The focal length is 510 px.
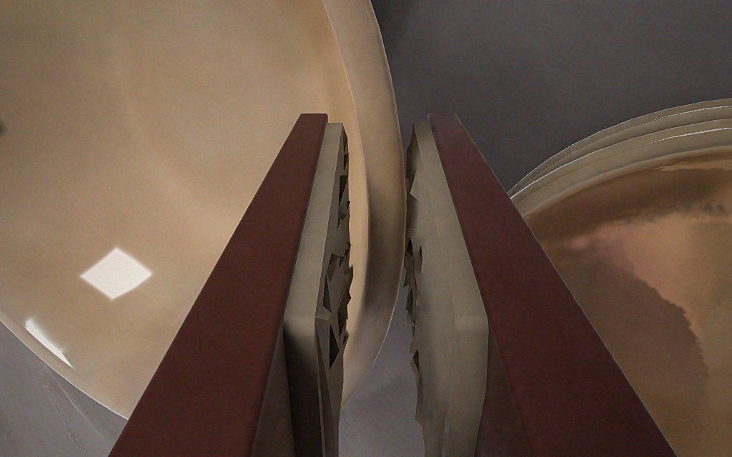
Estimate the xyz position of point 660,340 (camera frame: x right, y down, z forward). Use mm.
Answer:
(88, 33, 154)

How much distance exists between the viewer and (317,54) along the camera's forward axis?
9.4 centimetres

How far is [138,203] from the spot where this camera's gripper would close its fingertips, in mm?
90

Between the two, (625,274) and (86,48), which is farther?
(625,274)

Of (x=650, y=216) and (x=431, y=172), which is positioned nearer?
(x=431, y=172)

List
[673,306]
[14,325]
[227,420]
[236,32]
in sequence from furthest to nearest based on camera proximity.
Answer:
1. [673,306]
2. [14,325]
3. [236,32]
4. [227,420]

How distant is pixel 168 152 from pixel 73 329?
0.162 feet

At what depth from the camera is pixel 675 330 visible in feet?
0.49

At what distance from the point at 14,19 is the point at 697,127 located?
142 mm

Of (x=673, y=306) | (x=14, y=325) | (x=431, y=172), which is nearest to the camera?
(x=431, y=172)

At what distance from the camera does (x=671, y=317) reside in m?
0.15

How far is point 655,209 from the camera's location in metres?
0.13

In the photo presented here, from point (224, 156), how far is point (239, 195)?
0.033ft

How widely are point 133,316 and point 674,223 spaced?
141mm

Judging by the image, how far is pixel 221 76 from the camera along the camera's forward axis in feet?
0.36

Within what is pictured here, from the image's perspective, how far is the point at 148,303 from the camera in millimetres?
130

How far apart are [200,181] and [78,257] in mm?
38

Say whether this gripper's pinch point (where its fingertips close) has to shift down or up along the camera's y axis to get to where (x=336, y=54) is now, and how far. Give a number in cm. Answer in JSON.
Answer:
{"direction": "up", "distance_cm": 2.5}

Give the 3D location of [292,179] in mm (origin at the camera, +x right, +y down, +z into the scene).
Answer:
(-7, -5, 48)

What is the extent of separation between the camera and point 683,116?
103 mm

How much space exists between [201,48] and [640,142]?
8.9 cm

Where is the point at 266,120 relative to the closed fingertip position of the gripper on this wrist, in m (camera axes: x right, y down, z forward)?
(-0.023, -0.019, 0.040)

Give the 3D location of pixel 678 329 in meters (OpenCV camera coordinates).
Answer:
(0.091, 0.029, 0.150)

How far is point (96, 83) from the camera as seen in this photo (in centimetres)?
12.8

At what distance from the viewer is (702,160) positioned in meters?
0.11

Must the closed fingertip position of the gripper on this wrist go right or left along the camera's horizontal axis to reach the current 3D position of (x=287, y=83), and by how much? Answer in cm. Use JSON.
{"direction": "left", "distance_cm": 1.7}

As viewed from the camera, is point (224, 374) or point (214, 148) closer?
point (224, 374)
